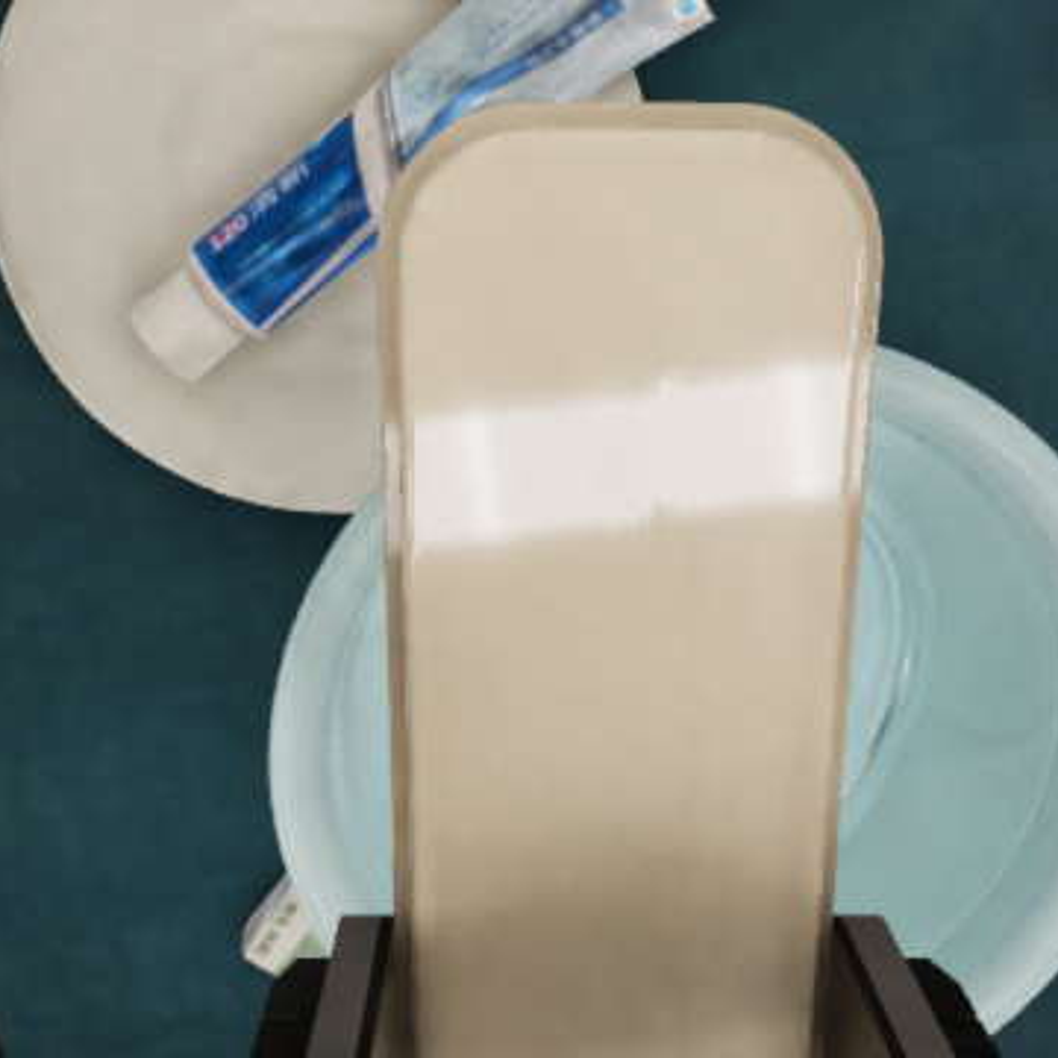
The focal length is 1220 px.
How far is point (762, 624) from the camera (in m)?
0.131
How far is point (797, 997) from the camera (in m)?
0.143
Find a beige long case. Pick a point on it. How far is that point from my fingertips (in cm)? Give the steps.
Where the fingertips would meet: pixel (609, 995), depth ≈ 15.0 cm
Beige long case: pixel (627, 683), depth ≈ 13.3 cm
Forward = object depth - fingertip depth = 13.3 - 15.0 = -1.7 cm
Right of the fingertips ≈ 0.1 cm
Down from the fingertips ≈ -4.1 cm
Distance = √(forward² + right² + down²) = √((-1.7)² + 0.1² + (-4.1)²) = 4.4 cm
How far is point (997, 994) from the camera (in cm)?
37.9
